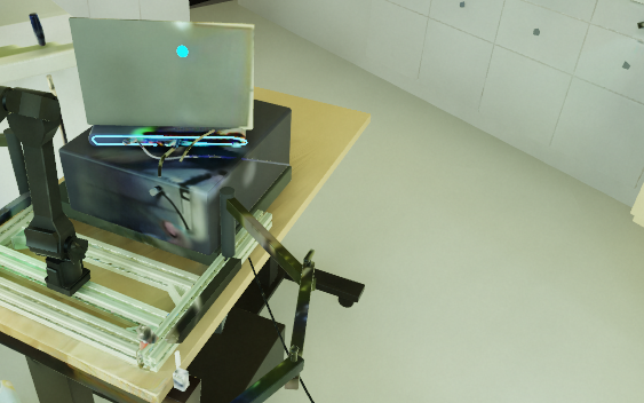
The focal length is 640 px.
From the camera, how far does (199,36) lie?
1.251 meters

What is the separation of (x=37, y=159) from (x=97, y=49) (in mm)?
308

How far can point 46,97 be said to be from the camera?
0.993 m

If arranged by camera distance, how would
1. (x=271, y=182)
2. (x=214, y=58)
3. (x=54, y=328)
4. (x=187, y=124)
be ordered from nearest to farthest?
(x=54, y=328) → (x=214, y=58) → (x=187, y=124) → (x=271, y=182)

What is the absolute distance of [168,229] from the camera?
1330mm

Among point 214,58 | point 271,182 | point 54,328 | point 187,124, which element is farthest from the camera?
point 271,182

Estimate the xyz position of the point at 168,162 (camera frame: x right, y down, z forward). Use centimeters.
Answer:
(-32.0, -8.2, 131.7)

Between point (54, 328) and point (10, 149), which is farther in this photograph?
point (10, 149)

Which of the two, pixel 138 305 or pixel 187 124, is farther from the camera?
pixel 187 124

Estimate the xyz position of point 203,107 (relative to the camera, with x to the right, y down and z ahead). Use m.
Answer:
(-0.252, -0.200, 1.347)

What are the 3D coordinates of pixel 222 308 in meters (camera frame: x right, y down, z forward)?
(-0.202, 0.216, 1.276)

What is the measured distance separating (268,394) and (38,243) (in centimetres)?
55.7

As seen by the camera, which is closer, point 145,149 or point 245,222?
point 245,222

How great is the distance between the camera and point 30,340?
1185mm

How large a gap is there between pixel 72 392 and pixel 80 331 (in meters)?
0.195

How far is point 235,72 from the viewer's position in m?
1.303

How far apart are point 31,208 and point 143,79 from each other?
1.396ft

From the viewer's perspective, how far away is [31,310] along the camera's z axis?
3.913 ft

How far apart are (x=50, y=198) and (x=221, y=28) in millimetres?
458

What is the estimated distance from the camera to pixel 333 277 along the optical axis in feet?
7.907

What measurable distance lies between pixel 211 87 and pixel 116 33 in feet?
0.695

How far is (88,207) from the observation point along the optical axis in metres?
1.396

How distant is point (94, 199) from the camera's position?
4.505ft
